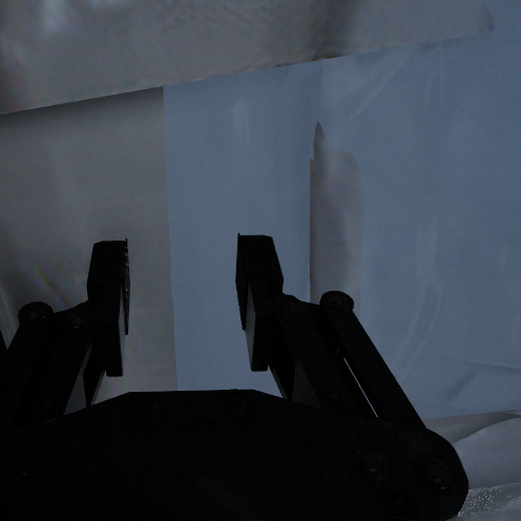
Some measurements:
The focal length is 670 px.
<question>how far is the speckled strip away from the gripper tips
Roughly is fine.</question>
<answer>18 cm.</answer>
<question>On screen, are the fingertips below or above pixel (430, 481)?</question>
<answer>Above.</answer>
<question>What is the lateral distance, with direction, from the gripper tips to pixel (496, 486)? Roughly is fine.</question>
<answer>12 cm right.</answer>
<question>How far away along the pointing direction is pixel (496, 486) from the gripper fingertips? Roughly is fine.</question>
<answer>1 cm.</answer>
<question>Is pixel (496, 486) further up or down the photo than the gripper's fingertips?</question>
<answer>Down.</answer>
